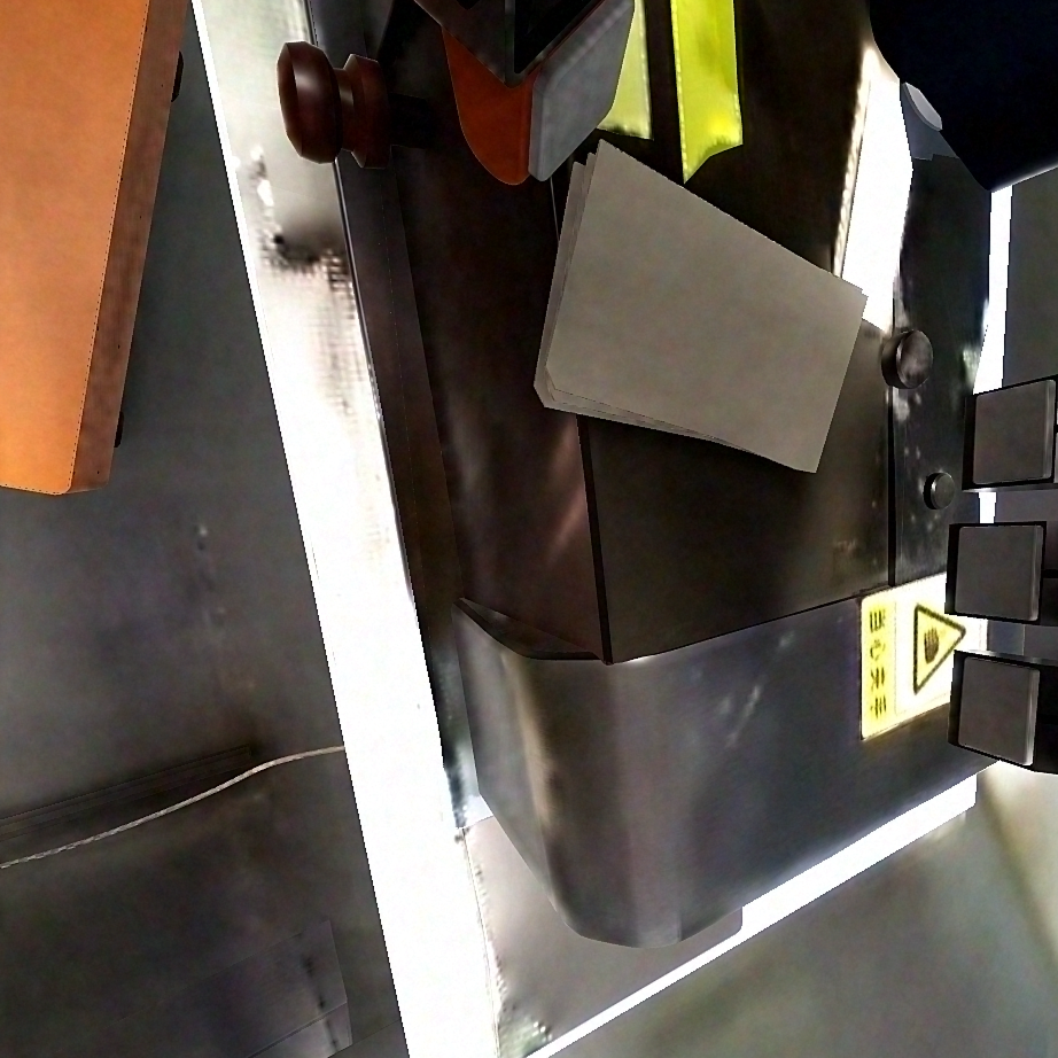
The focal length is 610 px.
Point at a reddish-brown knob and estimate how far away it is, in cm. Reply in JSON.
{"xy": [310, 94], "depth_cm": 19.9}
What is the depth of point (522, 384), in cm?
20.9
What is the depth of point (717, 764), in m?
0.224
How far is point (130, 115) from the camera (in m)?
0.539
